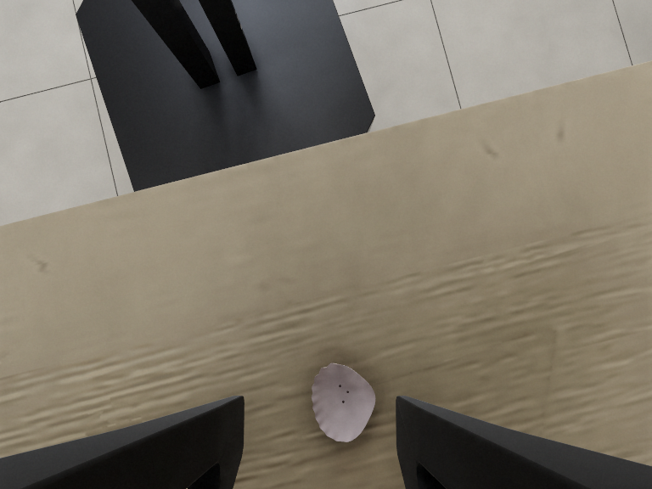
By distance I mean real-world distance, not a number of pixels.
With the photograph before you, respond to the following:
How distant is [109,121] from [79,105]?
4.67 inches

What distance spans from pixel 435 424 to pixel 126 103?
838 millimetres

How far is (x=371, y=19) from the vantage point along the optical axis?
864mm

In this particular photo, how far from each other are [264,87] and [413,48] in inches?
23.26

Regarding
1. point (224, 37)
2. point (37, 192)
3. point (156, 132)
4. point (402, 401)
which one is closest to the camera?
point (402, 401)

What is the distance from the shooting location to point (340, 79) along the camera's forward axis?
604 millimetres

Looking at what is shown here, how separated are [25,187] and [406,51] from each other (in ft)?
4.523

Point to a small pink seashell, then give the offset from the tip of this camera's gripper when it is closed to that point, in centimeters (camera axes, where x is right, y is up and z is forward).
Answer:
(337, 389), offset (0.6, -1.1, 3.4)

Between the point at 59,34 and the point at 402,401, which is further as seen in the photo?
the point at 59,34

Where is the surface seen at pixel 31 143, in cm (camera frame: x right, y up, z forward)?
(-100.5, 34.7, 85.9)

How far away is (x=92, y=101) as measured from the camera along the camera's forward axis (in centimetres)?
86.2

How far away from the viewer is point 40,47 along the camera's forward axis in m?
0.869

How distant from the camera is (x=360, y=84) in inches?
23.76

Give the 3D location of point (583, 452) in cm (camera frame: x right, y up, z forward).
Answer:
(2.7, -2.2, 2.6)

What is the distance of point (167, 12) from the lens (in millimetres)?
425

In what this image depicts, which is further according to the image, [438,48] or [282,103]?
[438,48]

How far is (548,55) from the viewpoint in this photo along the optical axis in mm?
855

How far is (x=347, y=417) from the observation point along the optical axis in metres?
0.097
